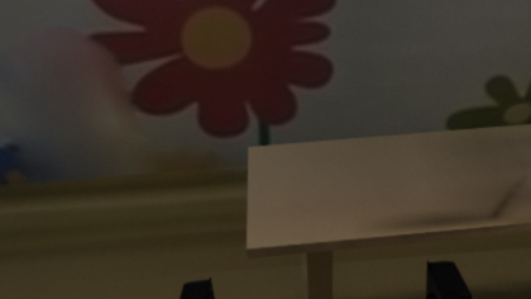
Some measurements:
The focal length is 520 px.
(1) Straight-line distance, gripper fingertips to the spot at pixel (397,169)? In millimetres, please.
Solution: 52 millimetres
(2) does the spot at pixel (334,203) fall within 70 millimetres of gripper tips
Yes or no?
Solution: yes
